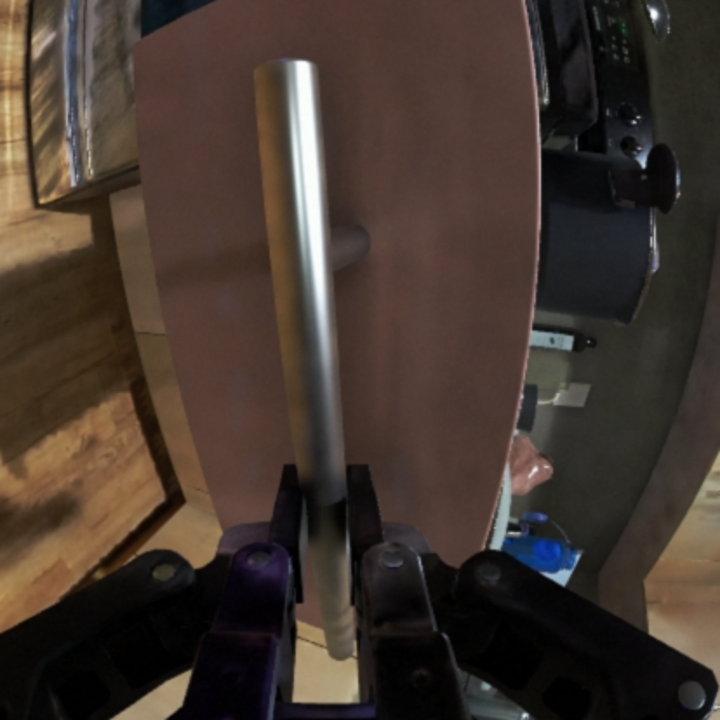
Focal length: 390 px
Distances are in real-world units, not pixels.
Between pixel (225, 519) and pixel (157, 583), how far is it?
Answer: 12.8 centimeters.
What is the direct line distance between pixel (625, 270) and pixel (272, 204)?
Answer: 43.1 centimeters.
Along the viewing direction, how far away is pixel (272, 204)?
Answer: 6.6 centimeters.
